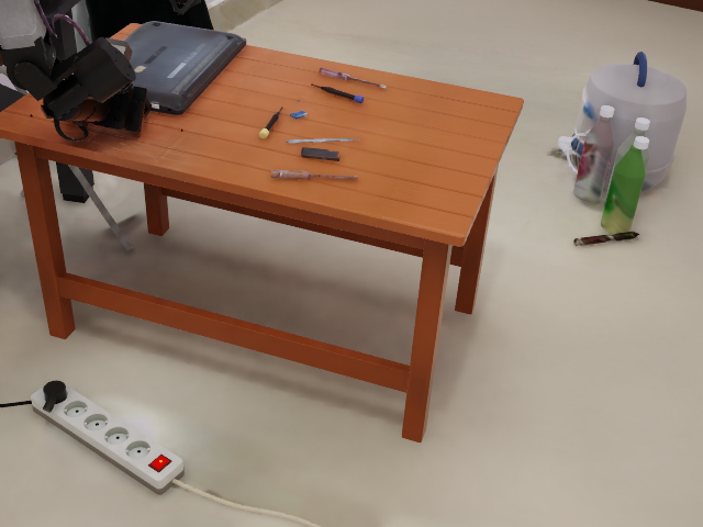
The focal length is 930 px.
The spot at pixel x=250, y=88 or the screwdriver @ x=279, y=175: which one is nearer the camera?
Answer: The screwdriver @ x=279, y=175
Compare the depth of the white power strip @ x=151, y=467 and the green bottle @ x=628, y=171. Which is farther?
Answer: The green bottle
From this vantage point, how far off is the black laptop @ x=231, y=57 in cm? Write numbers in words.
Answer: One hundred sixty-seven centimetres
